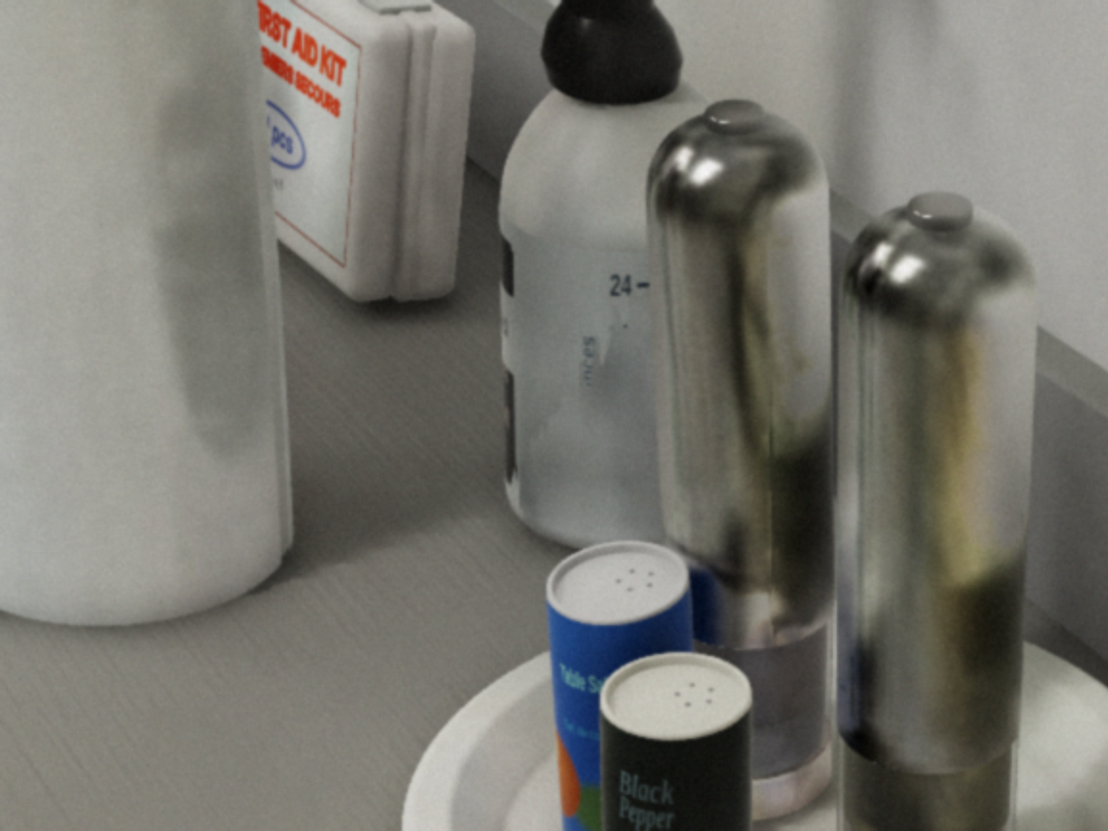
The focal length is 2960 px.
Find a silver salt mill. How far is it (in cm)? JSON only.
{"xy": [720, 506], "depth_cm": 83.9}
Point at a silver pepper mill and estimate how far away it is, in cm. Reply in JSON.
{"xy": [941, 324], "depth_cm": 73.9}
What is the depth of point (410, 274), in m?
1.20
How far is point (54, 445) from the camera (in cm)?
96.2
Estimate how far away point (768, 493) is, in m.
0.84
